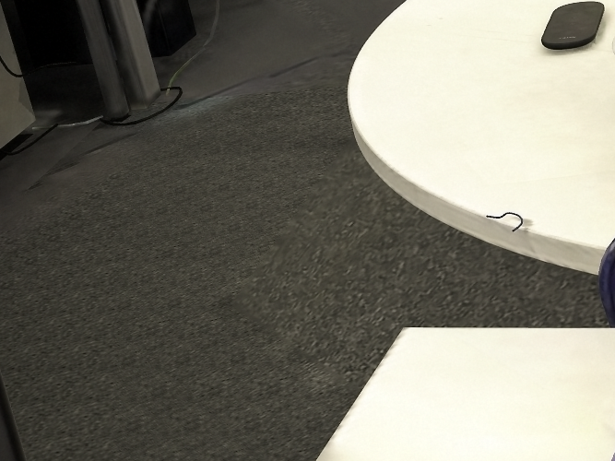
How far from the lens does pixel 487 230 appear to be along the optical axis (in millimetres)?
1218

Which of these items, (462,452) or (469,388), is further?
(469,388)

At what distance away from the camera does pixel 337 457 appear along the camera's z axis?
90.5cm

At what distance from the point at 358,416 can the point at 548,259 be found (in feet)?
0.939

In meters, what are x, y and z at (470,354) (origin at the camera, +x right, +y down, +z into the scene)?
(0.100, 0.076, 0.979)

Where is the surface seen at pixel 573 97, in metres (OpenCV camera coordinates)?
(0.234, -0.117, 1.401)

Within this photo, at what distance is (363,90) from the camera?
153.1 cm

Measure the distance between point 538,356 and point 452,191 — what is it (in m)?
0.328

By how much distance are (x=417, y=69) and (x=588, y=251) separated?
0.465 meters

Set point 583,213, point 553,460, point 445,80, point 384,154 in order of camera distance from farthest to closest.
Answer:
point 445,80, point 384,154, point 583,213, point 553,460

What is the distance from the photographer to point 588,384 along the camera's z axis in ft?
3.010

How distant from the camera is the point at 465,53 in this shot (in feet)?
5.156

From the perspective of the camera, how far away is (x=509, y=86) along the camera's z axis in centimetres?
146.0

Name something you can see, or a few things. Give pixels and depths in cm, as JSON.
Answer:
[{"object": "black flat case", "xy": [569, 31], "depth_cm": 153.6}]

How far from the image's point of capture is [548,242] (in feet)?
3.814

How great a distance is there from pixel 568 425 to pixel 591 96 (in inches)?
22.41

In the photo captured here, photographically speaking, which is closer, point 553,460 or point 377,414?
point 553,460

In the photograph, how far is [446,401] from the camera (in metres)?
0.934
